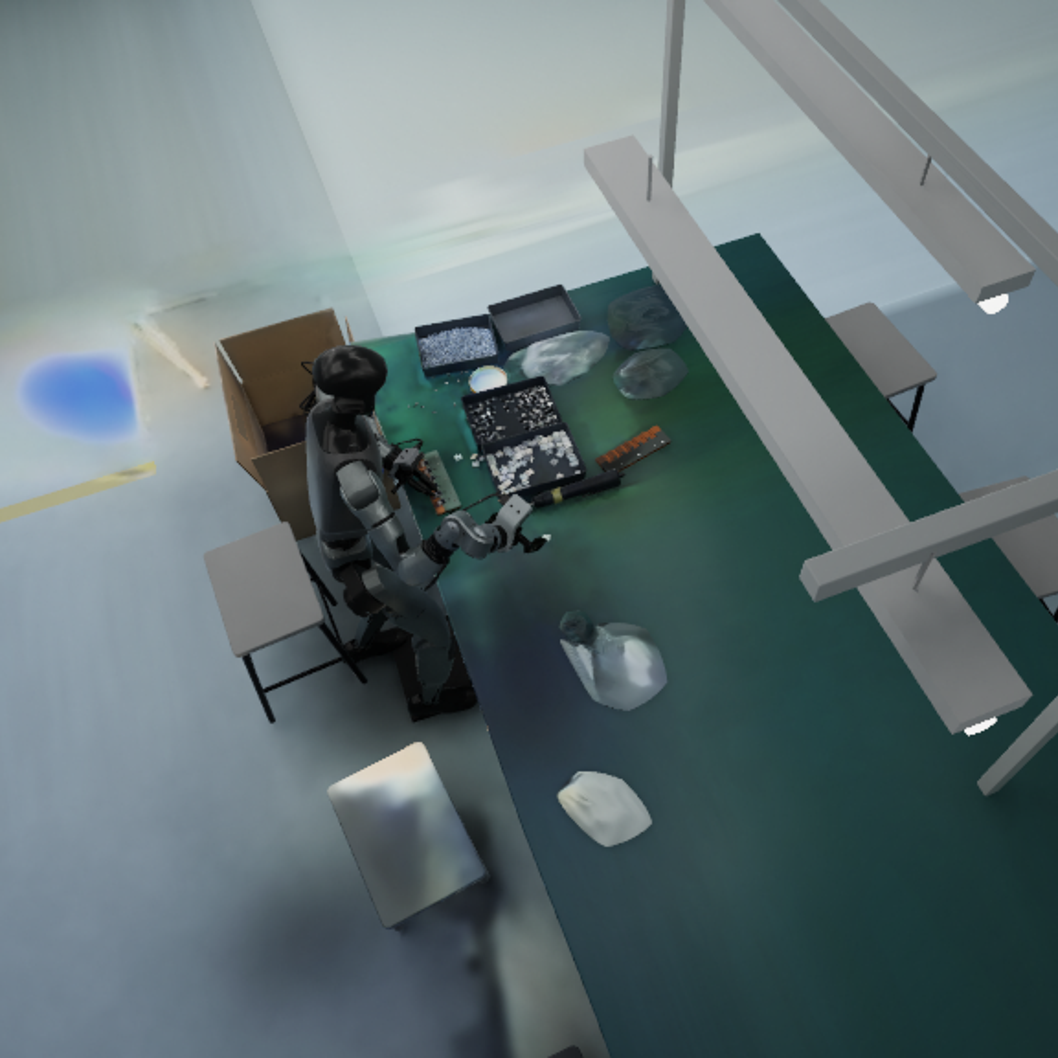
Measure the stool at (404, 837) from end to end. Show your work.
Real span: about 35.5 cm
Opposite edges: (368, 766), (437, 903)
Span in the image = sqrt((437 - 368)^2 + (903 - 766)^2) = 153 px
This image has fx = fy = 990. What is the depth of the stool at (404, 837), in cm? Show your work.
Distance = focal length * real span / span in the image = 990 * 35.5 / 153 = 229.7 cm
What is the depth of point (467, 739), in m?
2.799
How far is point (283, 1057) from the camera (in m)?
2.379
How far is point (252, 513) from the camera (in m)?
3.276
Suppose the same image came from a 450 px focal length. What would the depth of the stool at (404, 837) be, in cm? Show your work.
Distance = focal length * real span / span in the image = 450 * 35.5 / 153 = 104.4 cm
